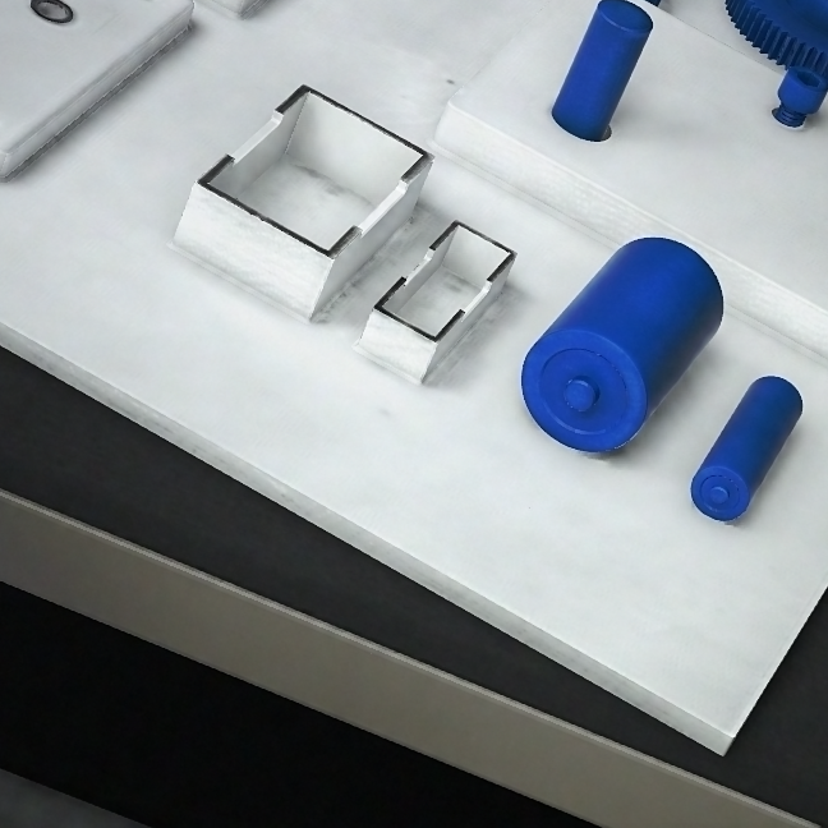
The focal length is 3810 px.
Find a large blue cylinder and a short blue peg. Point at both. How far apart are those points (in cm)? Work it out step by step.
Large blue cylinder: pixel (665, 299), depth ≈ 94.0 cm
Short blue peg: pixel (594, 113), depth ≈ 102.2 cm
Offset across the image ≈ 5.4 cm
Depth offset = 102.2 − 94.0 = 8.2 cm
Total distance = √(offset across the image² + depth offset²) = √(5.4² + 8.2²) = 9.8 cm
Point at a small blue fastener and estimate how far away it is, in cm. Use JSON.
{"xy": [803, 96], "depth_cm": 106.4}
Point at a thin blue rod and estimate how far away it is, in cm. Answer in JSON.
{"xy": [737, 455], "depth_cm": 93.0}
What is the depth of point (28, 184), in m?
0.94
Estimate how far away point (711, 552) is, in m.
0.92
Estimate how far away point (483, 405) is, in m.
0.94
